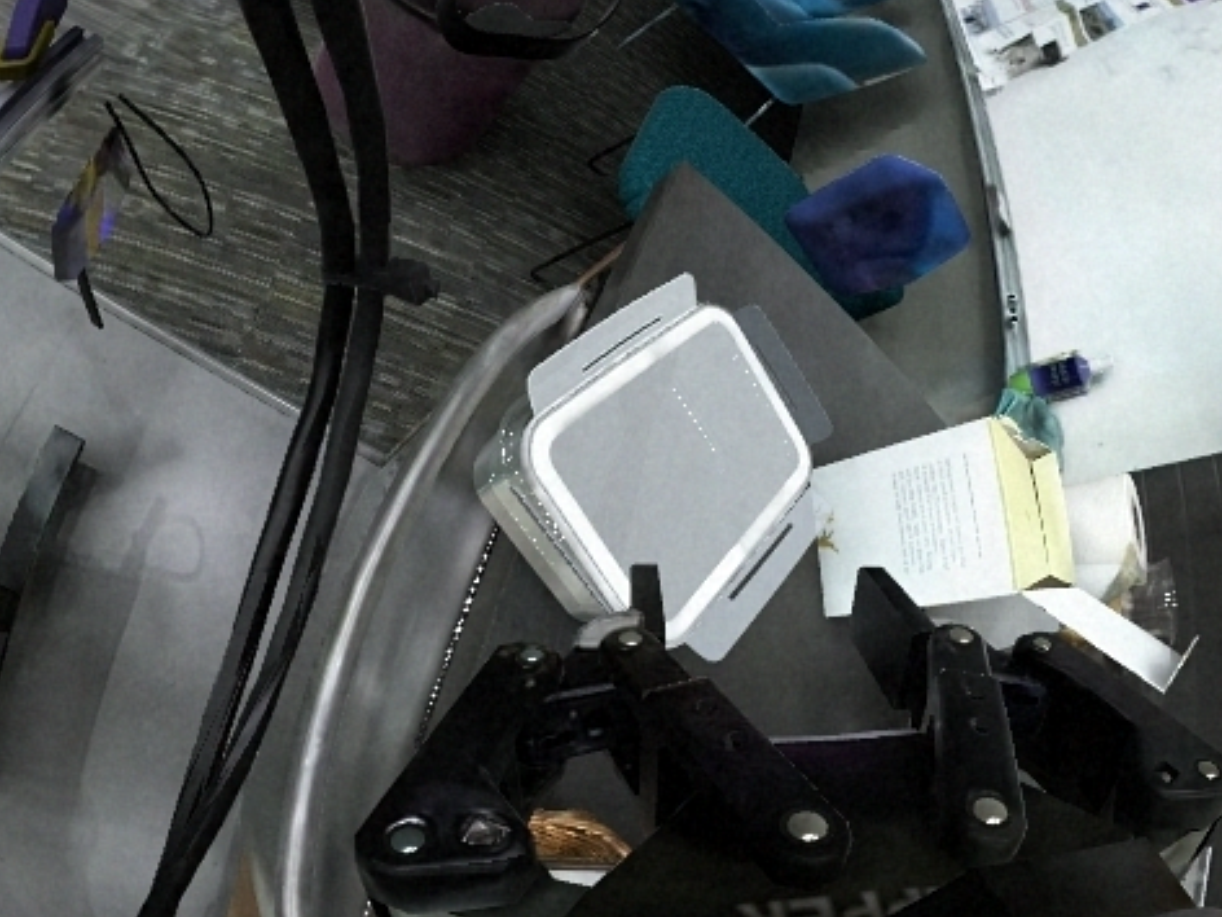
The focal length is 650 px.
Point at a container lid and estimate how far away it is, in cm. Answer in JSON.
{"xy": [697, 475], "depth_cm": 32.8}
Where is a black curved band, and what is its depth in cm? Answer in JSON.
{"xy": [513, 37], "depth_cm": 79.4}
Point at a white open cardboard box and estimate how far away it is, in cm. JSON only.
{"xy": [928, 490], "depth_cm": 41.1}
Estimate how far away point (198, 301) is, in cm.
93.7
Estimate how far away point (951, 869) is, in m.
0.070
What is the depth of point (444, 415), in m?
0.399
